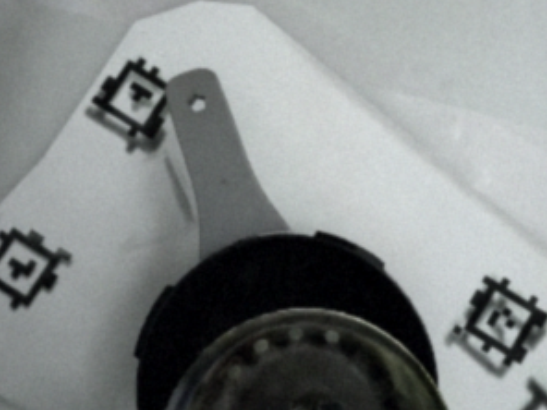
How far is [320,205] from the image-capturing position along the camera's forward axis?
0.883 feet

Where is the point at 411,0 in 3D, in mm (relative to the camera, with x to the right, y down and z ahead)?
(78, -115, 270)

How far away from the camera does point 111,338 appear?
0.897 feet

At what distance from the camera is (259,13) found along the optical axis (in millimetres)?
272

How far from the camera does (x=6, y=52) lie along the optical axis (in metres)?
0.281

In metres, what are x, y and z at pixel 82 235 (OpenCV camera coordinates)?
(-0.100, 0.015, 0.275)

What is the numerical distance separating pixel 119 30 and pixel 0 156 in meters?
0.094

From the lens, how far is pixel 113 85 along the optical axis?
0.275m

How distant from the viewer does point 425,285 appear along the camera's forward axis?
26.6 centimetres

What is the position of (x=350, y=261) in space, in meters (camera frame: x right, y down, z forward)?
(0.041, 0.029, 0.262)

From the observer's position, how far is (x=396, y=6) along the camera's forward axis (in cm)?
27.0

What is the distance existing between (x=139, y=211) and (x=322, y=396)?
15.1cm

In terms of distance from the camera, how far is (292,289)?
26.6 cm

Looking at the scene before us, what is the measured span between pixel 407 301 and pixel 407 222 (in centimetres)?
8.5

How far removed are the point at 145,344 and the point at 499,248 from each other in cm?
18.5

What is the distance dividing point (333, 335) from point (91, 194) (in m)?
0.169

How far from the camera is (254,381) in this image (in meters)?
0.164
